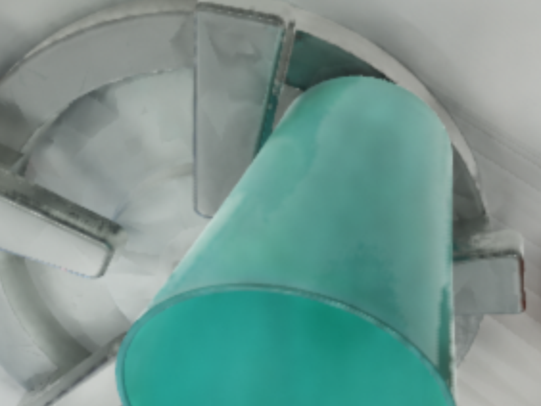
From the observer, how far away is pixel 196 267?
101 mm

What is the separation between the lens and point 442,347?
0.097 m

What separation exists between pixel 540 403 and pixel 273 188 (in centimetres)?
13.1

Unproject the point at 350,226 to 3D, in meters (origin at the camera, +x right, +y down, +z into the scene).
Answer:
(0.012, 0.003, 0.102)

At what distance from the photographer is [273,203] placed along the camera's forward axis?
108mm

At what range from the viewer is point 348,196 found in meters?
0.108

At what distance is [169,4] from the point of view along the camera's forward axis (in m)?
0.151

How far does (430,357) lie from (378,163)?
0.037 m

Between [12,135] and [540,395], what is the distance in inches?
6.00

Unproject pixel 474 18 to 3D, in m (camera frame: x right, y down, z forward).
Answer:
(0.045, -0.041, 0.148)

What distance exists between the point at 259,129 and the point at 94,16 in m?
0.047

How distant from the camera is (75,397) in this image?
0.612 ft

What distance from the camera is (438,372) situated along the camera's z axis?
0.304 feet

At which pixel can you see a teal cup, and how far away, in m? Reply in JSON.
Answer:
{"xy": [292, 284], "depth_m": 0.091}

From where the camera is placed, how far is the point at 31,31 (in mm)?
167
